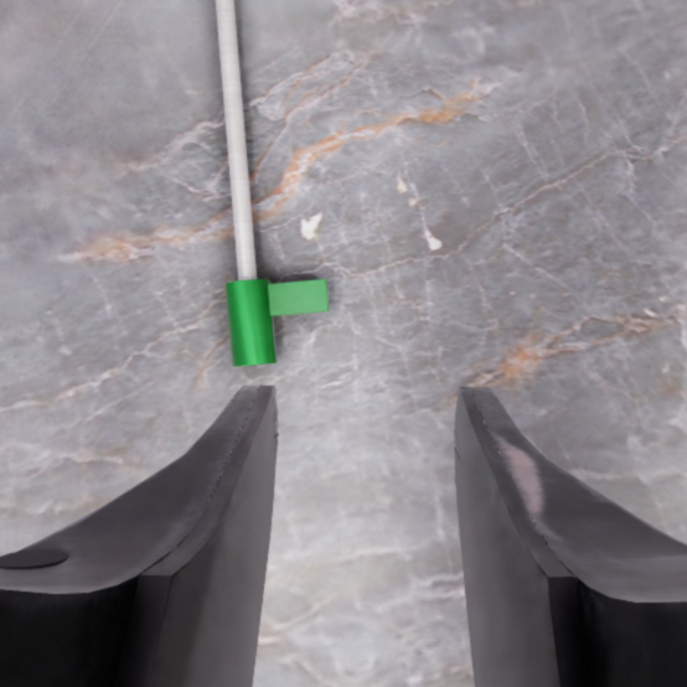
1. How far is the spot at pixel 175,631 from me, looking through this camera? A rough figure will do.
7cm from the camera.
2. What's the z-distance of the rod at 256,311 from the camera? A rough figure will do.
31cm.
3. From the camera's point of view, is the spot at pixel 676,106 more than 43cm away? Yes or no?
No.
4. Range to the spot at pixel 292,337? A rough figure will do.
About 33cm from the camera.
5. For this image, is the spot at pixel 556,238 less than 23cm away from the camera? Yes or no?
No.
